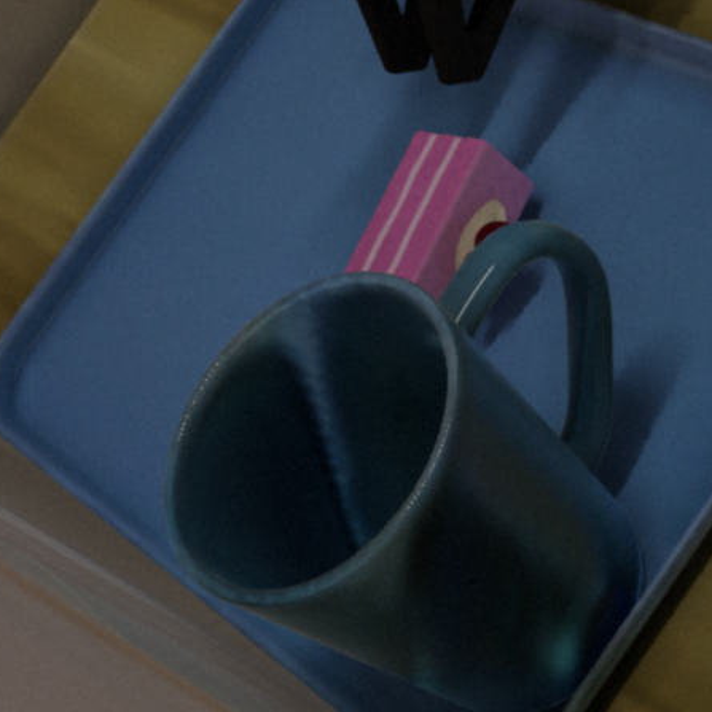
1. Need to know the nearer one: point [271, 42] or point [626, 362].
point [626, 362]
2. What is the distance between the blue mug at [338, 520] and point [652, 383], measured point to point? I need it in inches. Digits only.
3.7
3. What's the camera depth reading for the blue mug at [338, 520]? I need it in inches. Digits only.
22.2
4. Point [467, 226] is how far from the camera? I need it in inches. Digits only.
24.2
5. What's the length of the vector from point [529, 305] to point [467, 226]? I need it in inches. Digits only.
1.2
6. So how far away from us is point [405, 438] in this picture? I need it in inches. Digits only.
22.3
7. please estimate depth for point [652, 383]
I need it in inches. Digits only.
22.9
